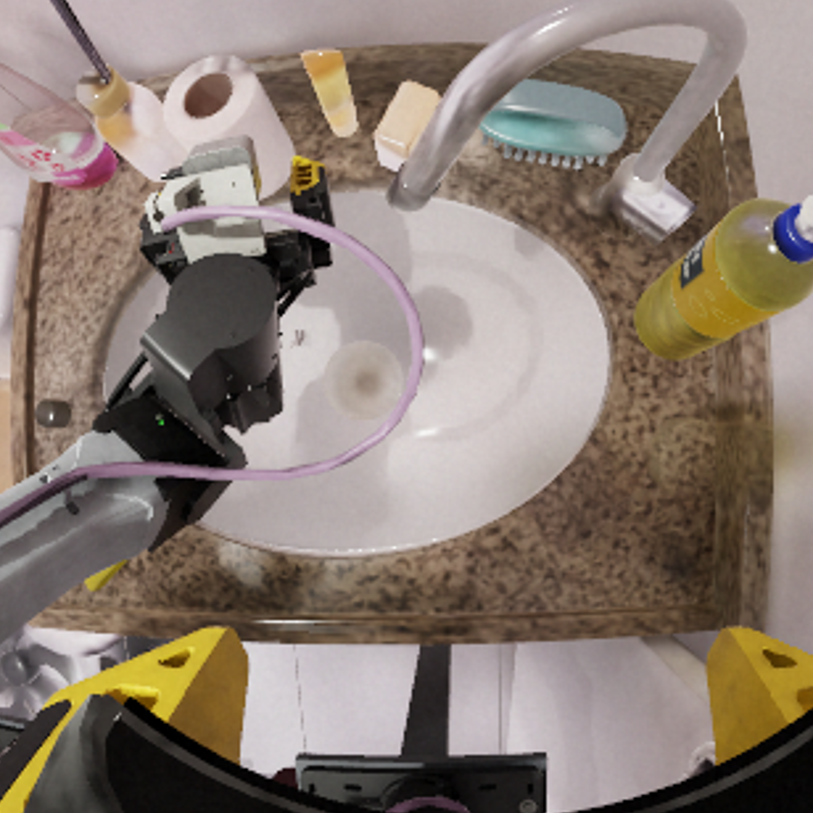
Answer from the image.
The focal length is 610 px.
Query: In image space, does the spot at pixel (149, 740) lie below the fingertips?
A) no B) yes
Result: B
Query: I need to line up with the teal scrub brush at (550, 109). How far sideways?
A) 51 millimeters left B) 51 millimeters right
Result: B
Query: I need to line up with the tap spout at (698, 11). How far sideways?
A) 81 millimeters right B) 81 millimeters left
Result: A
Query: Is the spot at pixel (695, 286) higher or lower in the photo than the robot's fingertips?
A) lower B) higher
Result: B
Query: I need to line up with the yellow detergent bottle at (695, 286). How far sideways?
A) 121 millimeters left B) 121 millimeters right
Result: B
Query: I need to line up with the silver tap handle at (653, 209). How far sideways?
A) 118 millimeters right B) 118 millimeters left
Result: A
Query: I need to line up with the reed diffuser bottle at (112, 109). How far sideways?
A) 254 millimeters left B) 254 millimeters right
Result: A
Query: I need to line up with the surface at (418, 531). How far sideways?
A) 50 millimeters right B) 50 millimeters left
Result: B
